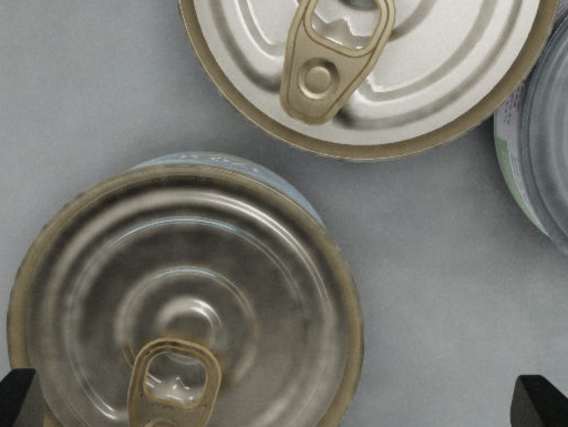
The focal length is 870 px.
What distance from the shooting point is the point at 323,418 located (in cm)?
21.5

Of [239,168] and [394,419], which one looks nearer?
[239,168]

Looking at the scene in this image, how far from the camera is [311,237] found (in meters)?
0.205

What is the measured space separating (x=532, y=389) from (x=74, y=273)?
0.112 metres

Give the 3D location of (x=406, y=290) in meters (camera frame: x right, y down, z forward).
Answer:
(0.036, 0.022, 0.252)

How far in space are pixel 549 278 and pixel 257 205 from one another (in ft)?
0.321

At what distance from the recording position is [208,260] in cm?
20.8

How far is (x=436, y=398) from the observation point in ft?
0.849

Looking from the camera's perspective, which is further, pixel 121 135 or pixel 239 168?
pixel 121 135

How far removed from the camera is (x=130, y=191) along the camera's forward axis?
203mm

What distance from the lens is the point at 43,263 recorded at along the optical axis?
0.678 ft

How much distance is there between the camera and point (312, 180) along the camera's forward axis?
0.804ft

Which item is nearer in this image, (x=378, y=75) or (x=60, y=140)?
(x=378, y=75)

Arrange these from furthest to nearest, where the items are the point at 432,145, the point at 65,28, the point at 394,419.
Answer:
the point at 394,419 > the point at 65,28 > the point at 432,145

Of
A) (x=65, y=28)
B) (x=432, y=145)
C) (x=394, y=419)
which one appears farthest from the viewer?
(x=394, y=419)

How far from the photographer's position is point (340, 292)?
208 mm

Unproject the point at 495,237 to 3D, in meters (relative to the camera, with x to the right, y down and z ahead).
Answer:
(0.061, 0.007, 0.249)

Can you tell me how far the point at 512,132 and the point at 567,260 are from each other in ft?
0.172

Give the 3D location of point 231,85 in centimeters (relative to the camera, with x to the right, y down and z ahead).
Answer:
(-1.2, -2.9, 19.8)

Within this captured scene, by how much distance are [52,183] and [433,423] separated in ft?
0.434

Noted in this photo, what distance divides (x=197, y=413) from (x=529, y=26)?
12.1 cm

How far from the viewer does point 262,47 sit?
7.73 inches

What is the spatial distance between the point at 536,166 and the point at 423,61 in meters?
0.040
